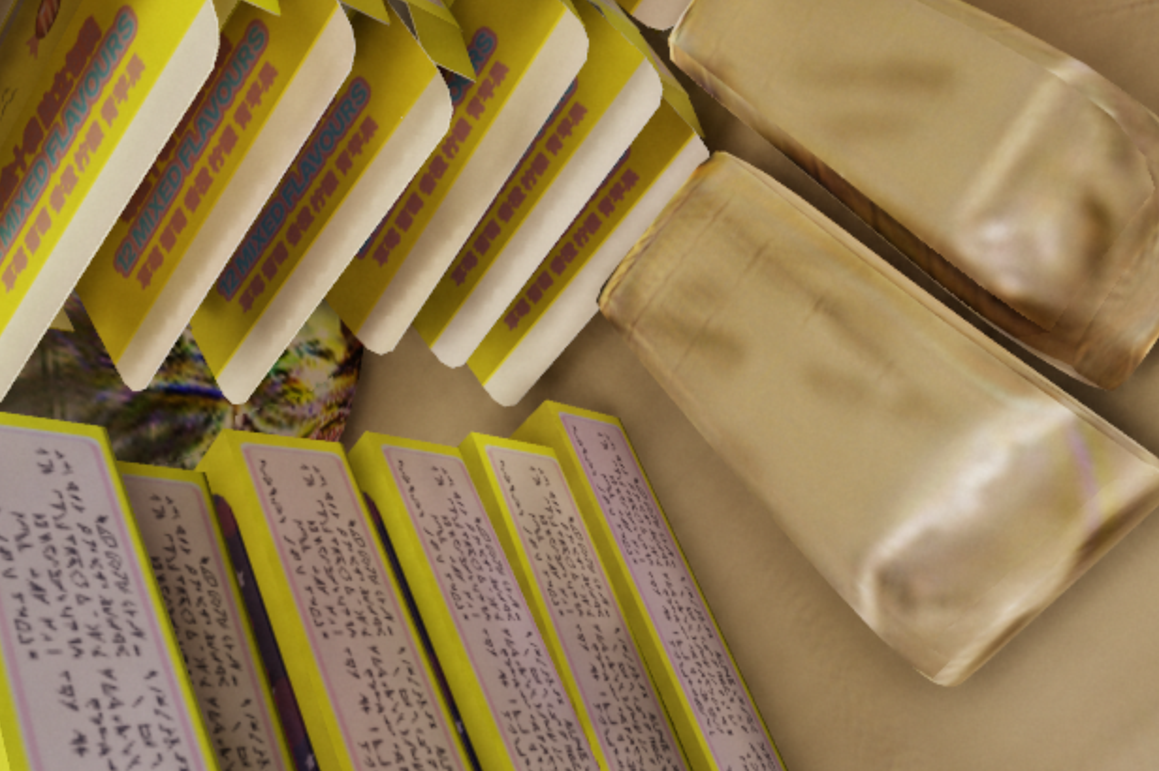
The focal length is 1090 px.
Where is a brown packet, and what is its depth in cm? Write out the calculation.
Pixel: (1065, 219)
Opposite edges: (877, 234), (1025, 31)
Size in the image = √((1025 - 877)² + (234 - 31)²) = 251 px
Actual size ≈ 4.2 cm
Distance = focal length × actual size / size in the image = 1090 × 4.2 / 251 = 18.2 cm
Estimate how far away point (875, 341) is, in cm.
21.7
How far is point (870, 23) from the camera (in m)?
0.206
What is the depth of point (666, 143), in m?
0.286
